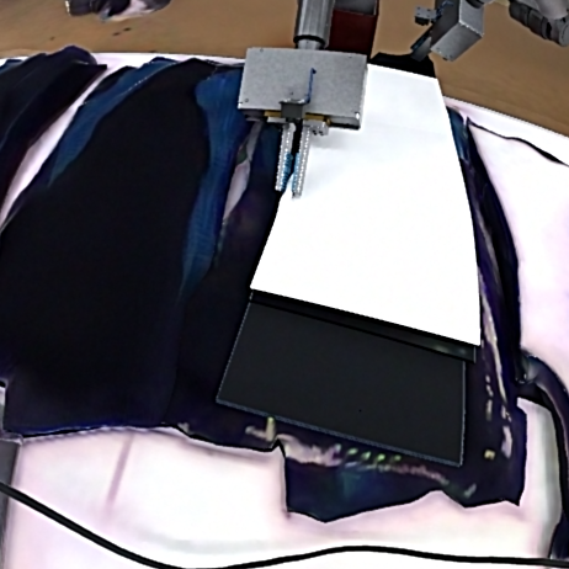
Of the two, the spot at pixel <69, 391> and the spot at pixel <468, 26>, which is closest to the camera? the spot at pixel <69, 391>
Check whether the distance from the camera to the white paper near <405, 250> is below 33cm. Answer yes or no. no
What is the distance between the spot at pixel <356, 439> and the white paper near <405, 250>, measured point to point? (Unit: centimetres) 21.4cm
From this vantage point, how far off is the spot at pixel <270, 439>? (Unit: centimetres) 45.0cm
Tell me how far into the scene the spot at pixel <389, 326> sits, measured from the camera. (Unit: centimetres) 48.8cm
